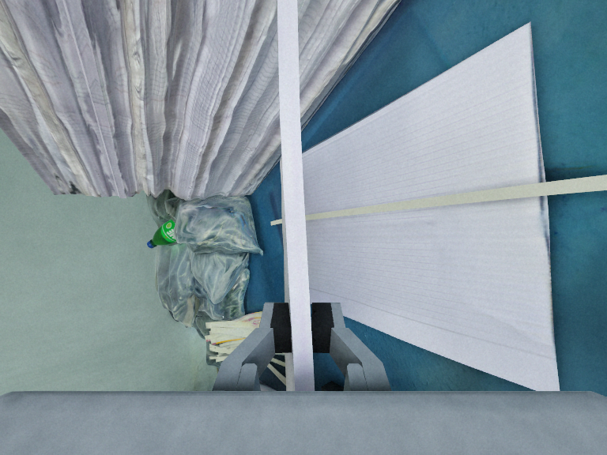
TCP line-up move for the cream strip @ column 518, row 193: Right: 17.6 centimeters / up: 3.8 centimeters
the cream strip @ column 518, row 193 depth estimate: 18.0 centimeters
